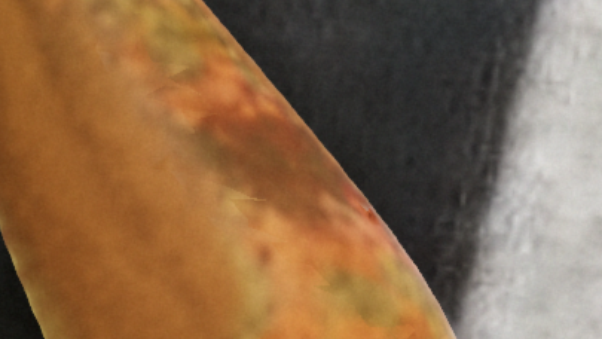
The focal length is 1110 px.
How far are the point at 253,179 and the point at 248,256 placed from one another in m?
0.011

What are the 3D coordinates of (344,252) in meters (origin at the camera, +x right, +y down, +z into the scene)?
(0.006, 0.011, 0.146)

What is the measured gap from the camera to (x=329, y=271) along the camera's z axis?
14.3 centimetres

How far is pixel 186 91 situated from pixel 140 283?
0.027 metres

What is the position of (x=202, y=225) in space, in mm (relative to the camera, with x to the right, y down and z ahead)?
(-12, 7, 141)

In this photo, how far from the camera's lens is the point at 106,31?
14.8 centimetres

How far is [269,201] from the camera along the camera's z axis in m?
0.145

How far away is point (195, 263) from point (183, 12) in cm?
3.7

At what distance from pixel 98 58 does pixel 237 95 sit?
20 millimetres

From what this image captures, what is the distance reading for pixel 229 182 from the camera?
0.144 m

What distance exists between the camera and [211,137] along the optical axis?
14.6 cm

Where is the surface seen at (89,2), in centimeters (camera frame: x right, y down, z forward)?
(-2.8, -2.2, 14.8)

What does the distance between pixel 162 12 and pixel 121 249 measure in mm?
34

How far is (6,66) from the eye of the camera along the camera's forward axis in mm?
147

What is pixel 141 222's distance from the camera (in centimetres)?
14.1

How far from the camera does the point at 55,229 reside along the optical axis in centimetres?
14.4

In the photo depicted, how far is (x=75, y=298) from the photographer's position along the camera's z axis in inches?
5.69
